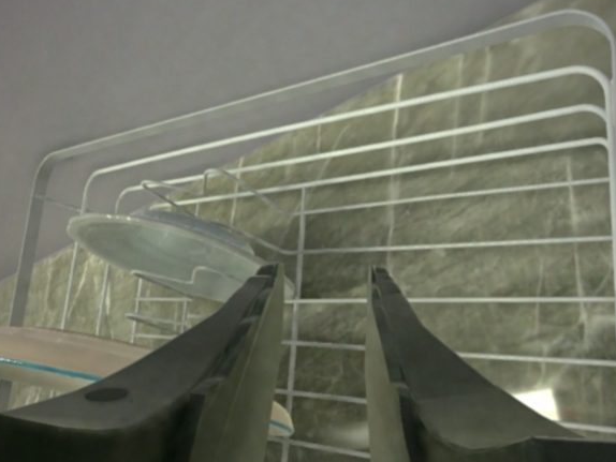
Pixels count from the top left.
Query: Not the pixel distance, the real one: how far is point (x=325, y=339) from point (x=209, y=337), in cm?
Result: Approx. 30.3 cm.
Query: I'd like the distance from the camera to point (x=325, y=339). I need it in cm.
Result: Approx. 39.4 cm.
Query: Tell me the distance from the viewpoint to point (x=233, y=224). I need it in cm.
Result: Approx. 47.2 cm.
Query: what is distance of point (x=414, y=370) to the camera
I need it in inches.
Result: Approx. 3.5 in.
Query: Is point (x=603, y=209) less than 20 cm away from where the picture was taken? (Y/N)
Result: N.
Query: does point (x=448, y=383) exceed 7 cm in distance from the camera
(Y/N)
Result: Y.
